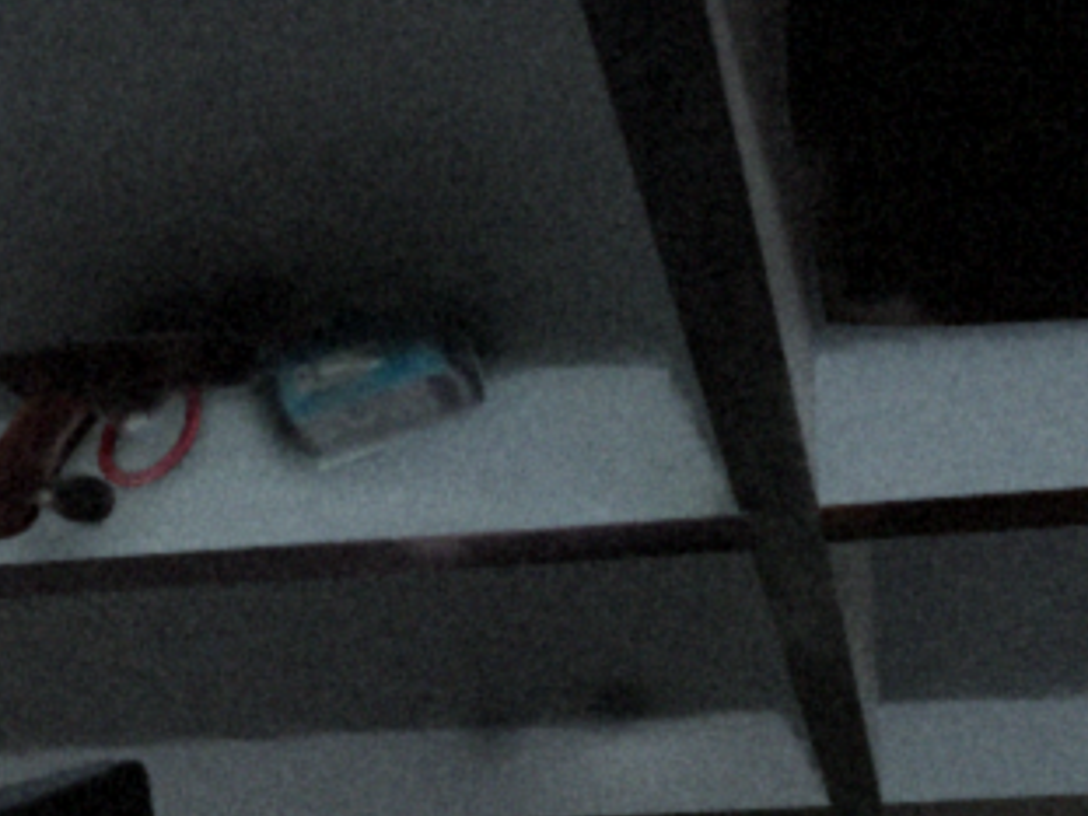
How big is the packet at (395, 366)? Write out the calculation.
True size ≈ 6.9 cm
Opposite edges: (280, 413), (468, 337)
Size in pixels = √((468 - 280)² + (413 - 337)²) = 203 px
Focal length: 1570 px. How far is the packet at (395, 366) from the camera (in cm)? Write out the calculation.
Depth = focal length × true size / size in pixels = 1570 × 6.9 / 203 = 53.4 cm
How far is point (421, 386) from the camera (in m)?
0.529
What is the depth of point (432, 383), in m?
0.529
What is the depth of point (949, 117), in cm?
44.7
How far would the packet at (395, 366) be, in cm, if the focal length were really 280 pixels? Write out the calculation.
Depth = focal length × true size / size in pixels = 280 × 6.9 / 203 = 9.5 cm
